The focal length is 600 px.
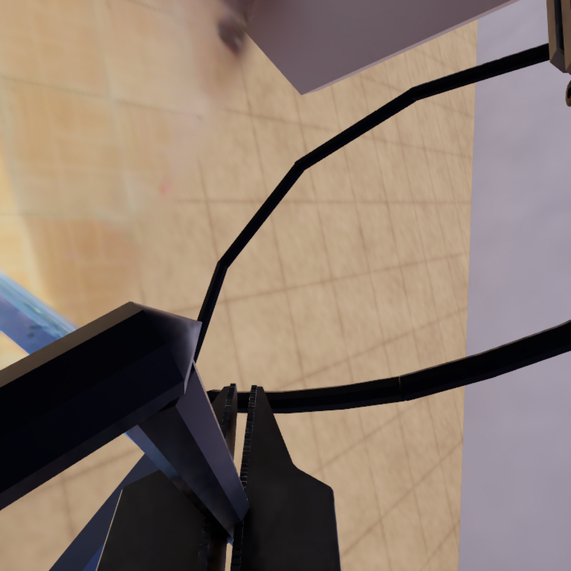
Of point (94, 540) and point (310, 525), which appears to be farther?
point (94, 540)

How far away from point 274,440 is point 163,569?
2.9 cm

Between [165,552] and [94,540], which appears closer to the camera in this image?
[165,552]

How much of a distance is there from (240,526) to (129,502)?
0.052 feet

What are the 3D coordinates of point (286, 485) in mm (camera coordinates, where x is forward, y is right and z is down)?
(84, 0, 28)

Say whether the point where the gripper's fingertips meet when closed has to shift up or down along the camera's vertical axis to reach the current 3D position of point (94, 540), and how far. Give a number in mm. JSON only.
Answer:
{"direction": "down", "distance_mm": 304}

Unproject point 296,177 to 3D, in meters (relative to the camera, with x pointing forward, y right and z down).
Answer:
(0.275, 0.005, -0.050)

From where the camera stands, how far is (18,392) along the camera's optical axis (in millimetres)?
28

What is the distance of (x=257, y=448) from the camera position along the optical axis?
0.093 m

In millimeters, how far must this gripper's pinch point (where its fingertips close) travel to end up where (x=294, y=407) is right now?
33

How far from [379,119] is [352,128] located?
0.041 feet

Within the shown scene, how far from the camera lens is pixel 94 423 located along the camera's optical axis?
1.14 inches

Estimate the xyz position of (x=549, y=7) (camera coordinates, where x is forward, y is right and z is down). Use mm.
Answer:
(148, 65, -69)

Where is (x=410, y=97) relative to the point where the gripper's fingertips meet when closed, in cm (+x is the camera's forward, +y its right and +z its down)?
(12.5, 5.9, -9.8)

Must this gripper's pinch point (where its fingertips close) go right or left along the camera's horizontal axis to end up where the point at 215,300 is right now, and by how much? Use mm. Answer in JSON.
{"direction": "left", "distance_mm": 23}

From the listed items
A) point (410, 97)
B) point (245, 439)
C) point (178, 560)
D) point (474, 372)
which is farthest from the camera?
point (410, 97)

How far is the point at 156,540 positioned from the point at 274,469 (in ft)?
0.065

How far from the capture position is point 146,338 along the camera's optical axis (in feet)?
0.099

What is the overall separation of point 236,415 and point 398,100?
0.580ft

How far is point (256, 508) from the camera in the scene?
0.080 m

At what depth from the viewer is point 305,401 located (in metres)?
0.149

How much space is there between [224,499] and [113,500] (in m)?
0.836

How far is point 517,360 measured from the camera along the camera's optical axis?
4.97 inches

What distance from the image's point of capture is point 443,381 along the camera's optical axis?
13.0 cm

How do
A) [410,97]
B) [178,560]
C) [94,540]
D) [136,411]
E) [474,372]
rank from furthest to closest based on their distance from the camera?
1. [94,540]
2. [410,97]
3. [474,372]
4. [178,560]
5. [136,411]

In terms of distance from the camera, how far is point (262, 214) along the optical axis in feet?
0.911
